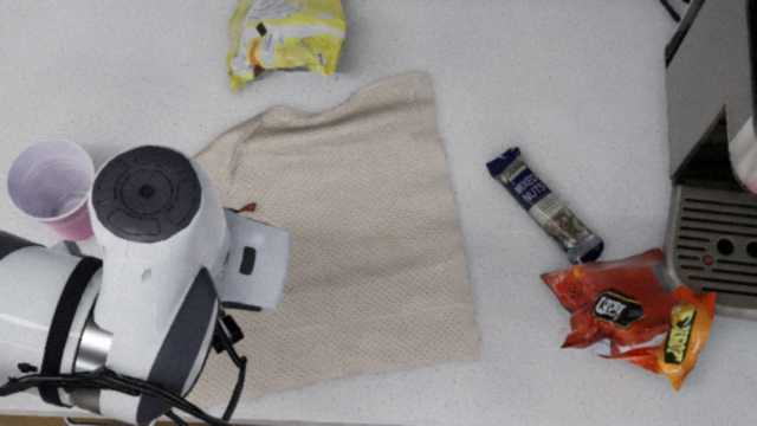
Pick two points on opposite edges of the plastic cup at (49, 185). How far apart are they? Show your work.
Real size ≈ 9.5 cm
Edge pixels: (49, 228), (51, 137)
Size in the image = √((51 - 49)² + (228 - 137)²) = 91 px
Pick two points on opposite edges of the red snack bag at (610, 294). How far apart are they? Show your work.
Real size ≈ 10.0 cm
Edge pixels: (603, 261), (623, 352)
Size in the image = √((623 - 603)² + (352 - 261)²) = 93 px
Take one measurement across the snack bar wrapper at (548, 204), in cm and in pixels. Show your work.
Real size ≈ 3.5 cm
Edge pixels: (533, 218), (557, 197)
Size in the image = √((557 - 533)² + (218 - 197)²) = 32 px
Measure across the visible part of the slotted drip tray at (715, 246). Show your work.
Real size ≈ 7.8 cm
Edge pixels: (673, 246), (746, 246)
Size in the image = 746 - 673 = 73 px
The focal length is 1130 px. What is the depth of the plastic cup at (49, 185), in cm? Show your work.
Distance from the camera = focal length × real size / size in the image = 1130 × 9.5 / 91 = 118.0 cm
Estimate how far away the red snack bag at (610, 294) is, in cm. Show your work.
Distance from the camera = focal length × real size / size in the image = 1130 × 10.0 / 93 = 121.5 cm
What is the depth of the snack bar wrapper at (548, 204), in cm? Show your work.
Distance from the camera = focal length × real size / size in the image = 1130 × 3.5 / 32 = 123.6 cm
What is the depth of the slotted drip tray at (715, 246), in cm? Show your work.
Distance from the camera = focal length × real size / size in the image = 1130 × 7.8 / 73 = 120.7 cm
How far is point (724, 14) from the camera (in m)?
1.08
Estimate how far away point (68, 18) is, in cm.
135.3
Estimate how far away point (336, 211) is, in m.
1.27
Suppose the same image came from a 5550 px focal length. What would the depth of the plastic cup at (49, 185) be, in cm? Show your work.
Distance from the camera = focal length × real size / size in the image = 5550 × 9.5 / 91 = 579.4 cm
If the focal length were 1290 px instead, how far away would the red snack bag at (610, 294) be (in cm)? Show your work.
Distance from the camera = focal length × real size / size in the image = 1290 × 10.0 / 93 = 138.7 cm
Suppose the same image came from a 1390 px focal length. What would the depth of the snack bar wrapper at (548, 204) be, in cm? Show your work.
Distance from the camera = focal length × real size / size in the image = 1390 × 3.5 / 32 = 152.0 cm
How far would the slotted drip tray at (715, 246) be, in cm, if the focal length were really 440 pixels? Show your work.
Distance from the camera = focal length × real size / size in the image = 440 × 7.8 / 73 = 47.0 cm
